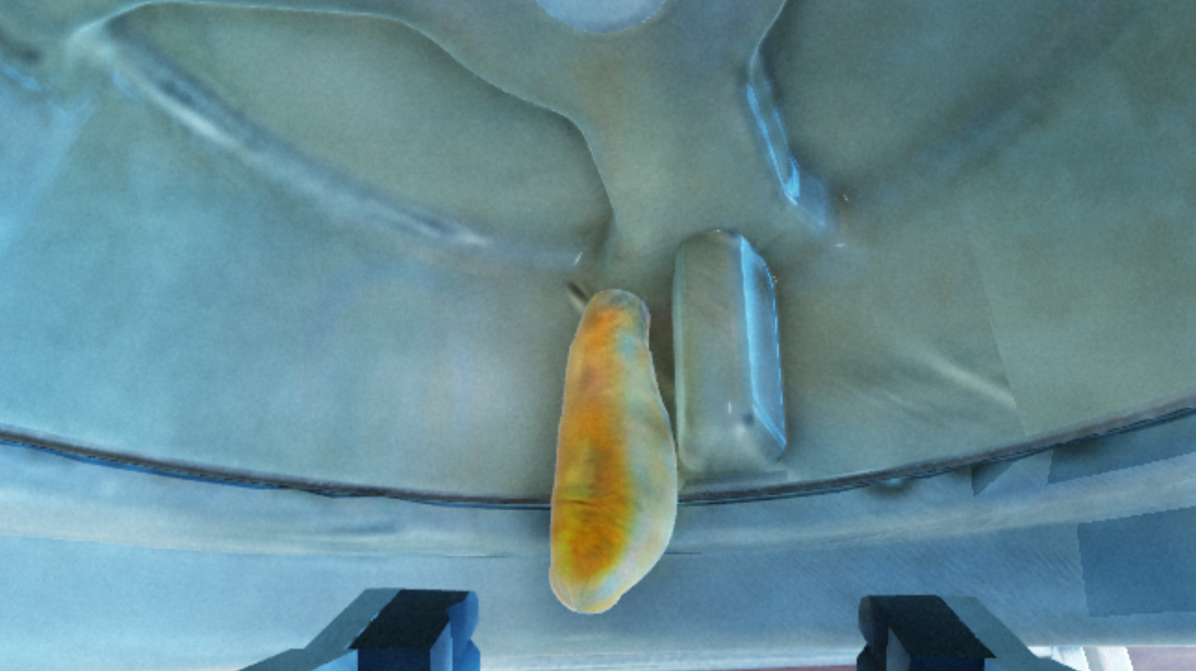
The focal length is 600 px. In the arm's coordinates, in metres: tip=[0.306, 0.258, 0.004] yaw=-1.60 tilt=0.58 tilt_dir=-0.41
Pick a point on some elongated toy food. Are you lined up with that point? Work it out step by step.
Elongated toy food: pixel (598, 545)
Going straight down, the gripper lands at: (584, 636)
Offset right in the image: about -0.004 m
Offset up in the image: about 0.019 m
Image right, in the arm's axes = (cos(yaw), sin(yaw)) = (cos(-1.60), sin(-1.60)) = (-0.029, -1.000)
Image up, in the arm's axes = (-sin(yaw), cos(yaw)) = (1.000, -0.029)
Move = offset right * image right + offset up * image up = -0.004 * (-0.029, -1.000) + 0.019 * (1.000, -0.029) = (0.019, 0.003) m
Target = tip + move = (0.306, 0.258) + (0.019, 0.003) = (0.325, 0.261) m
Distance to move = sqrt(0.019^2 + 0.003^2) = 0.019 m
Lined up (within 0.02 m)? 0.019 < 0.02, so yes
